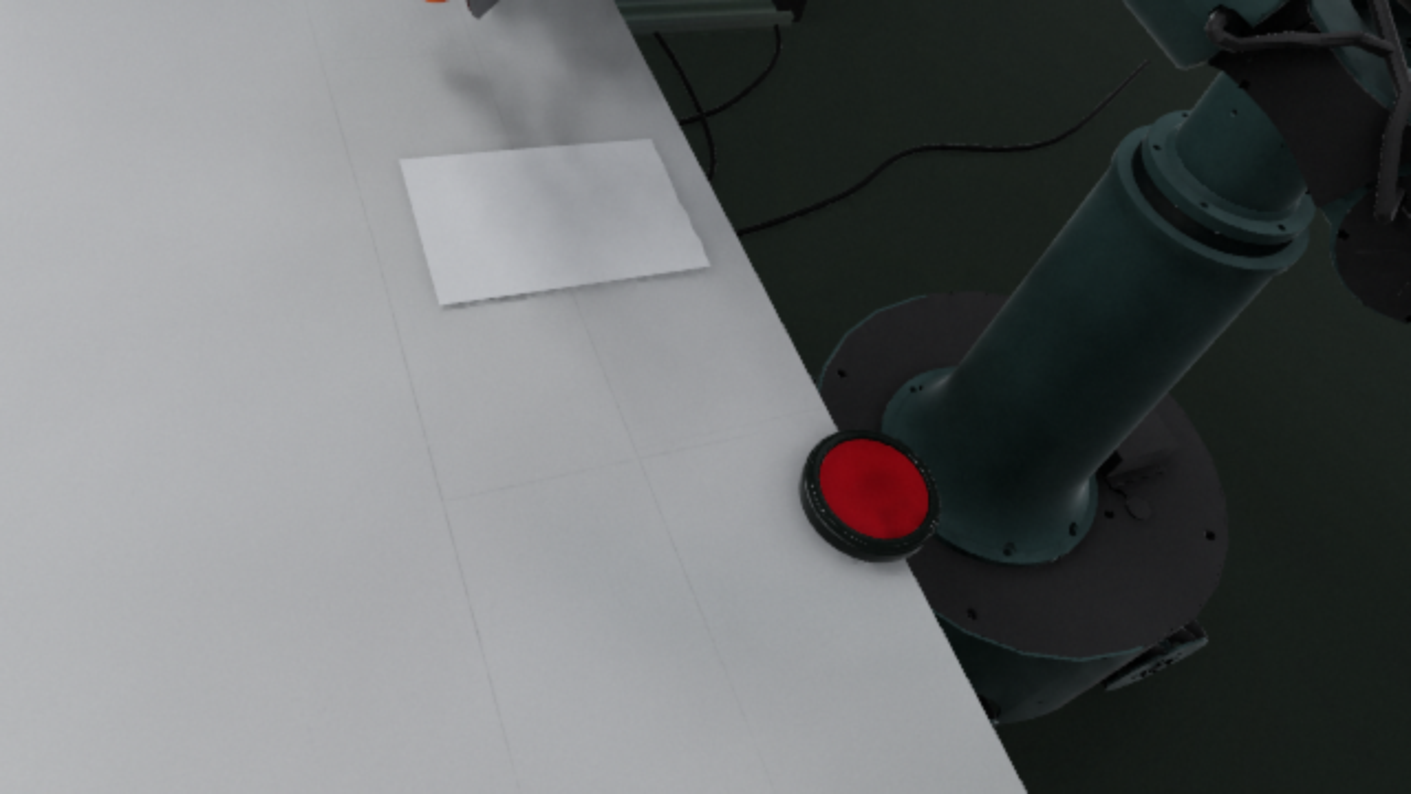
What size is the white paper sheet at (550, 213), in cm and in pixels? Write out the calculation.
Actual span ≈ 14.6 cm
Opposite edges: (419, 232), (676, 195)
Span in the image = √((676 - 419)² + (232 - 195)²) = 260 px
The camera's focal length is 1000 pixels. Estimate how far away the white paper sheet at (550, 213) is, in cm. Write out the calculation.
Distance = focal length · actual span / span in the image = 1000 · 14.6 / 260 = 56.2 cm
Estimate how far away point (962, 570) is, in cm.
101.9
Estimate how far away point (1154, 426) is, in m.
1.135
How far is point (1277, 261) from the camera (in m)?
0.747
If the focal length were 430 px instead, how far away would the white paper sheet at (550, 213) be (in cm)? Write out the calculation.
Distance = focal length · actual span / span in the image = 430 · 14.6 / 260 = 24.1 cm
